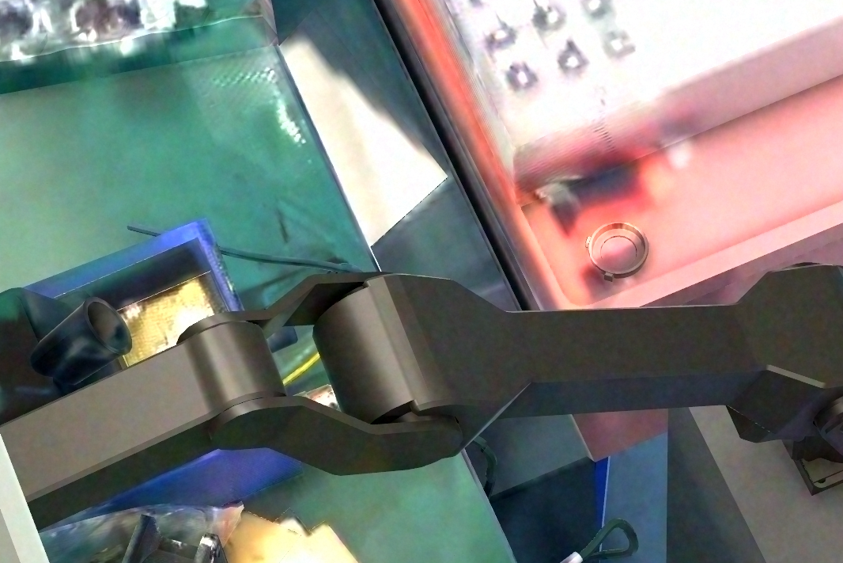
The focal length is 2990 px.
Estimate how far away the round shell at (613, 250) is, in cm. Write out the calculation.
Actual size ≈ 3.8 cm
Endpoints: (592, 262), (645, 235)
Size in pixels = √((645 - 592)² + (262 - 235)²) = 59 px
Distance from the camera = focal length × actual size / size in pixels = 2990 × 3.8 / 59 = 192.6 cm
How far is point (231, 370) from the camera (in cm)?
126.6
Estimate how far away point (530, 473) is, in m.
1.851
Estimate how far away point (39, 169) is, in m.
1.695
